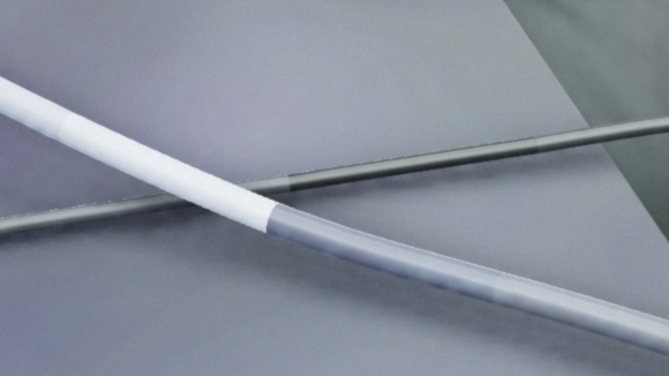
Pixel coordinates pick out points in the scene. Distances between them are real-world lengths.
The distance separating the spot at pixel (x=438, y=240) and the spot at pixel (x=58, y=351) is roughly 6.4 cm.
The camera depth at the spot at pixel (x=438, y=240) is 44.4 cm.
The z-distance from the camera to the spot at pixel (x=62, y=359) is 42.2 cm.
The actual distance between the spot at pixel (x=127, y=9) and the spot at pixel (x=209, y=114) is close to 3.4 cm.
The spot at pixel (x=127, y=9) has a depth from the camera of 49.4 cm.
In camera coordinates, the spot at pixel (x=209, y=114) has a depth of 47.0 cm.
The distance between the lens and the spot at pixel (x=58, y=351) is 42.4 cm.
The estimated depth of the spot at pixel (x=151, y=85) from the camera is 47.6 cm.
